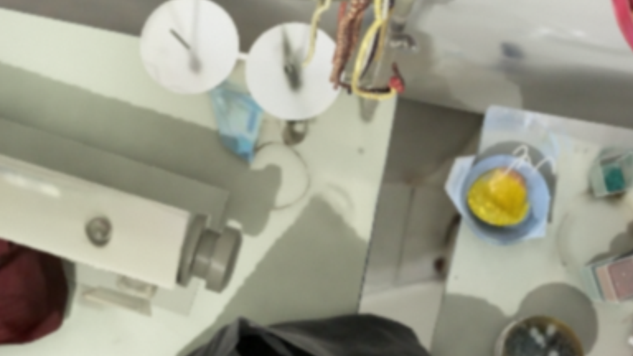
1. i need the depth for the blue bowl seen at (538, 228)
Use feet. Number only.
4.9
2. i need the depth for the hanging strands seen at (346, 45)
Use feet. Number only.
3.6
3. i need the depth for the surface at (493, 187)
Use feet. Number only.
4.9
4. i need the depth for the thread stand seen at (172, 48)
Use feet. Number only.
4.8
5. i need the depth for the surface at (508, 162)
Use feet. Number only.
4.9
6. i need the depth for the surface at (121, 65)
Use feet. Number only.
5.0
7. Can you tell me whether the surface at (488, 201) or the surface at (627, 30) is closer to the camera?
surface at (627, 30)
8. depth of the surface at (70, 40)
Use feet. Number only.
5.0
